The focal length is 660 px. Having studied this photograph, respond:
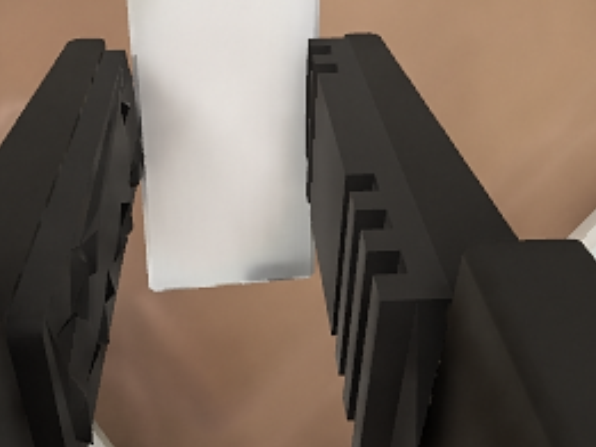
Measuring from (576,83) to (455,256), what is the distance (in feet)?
0.451

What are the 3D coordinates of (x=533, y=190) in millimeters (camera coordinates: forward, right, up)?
(154, 53, 8)

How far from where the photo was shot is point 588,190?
6.13 inches

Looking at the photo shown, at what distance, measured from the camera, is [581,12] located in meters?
0.163

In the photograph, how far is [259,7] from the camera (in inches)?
2.51

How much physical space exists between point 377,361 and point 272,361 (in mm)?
106

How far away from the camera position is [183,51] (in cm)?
6.5

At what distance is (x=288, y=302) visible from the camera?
0.145 metres

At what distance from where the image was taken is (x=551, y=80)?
0.159m

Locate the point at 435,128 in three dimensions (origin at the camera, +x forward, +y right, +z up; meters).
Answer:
(0.051, 0.010, 0.007)

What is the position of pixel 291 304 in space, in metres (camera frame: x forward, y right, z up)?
(0.145, -0.002, -0.017)

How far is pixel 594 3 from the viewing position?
16.4cm

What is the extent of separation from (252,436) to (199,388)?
14mm

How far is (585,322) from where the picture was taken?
0.030 m

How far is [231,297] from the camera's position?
144mm
